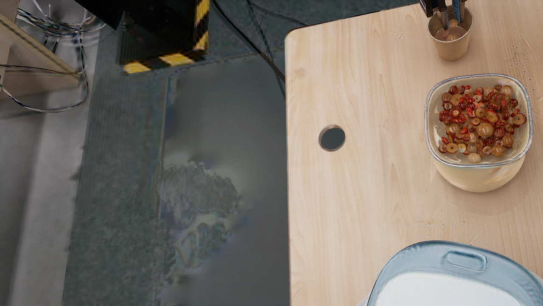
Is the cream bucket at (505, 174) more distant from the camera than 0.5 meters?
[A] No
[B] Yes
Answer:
B
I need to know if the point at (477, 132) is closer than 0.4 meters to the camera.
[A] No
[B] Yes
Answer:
A
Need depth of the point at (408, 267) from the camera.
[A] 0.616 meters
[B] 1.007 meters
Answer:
A
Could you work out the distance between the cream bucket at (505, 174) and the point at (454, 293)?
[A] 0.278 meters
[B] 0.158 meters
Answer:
A
